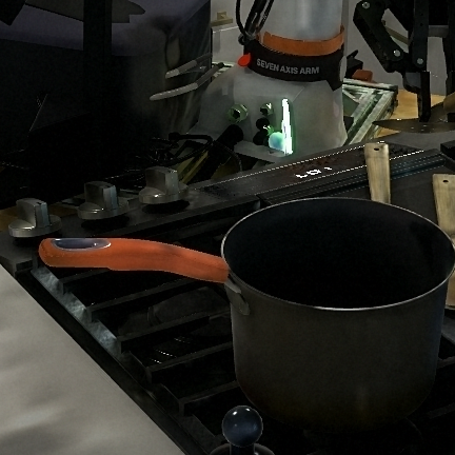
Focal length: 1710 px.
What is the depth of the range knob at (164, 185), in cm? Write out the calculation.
Real size: about 4.6 cm
Opposite edges: (146, 185), (187, 185)
Size in the image = 187 - 146 = 41 px
Distance = focal length * real size / size in the image = 1710 * 4.6 / 41 = 191.9 cm
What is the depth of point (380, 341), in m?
1.34
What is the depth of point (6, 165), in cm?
219.1
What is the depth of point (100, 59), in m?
2.10
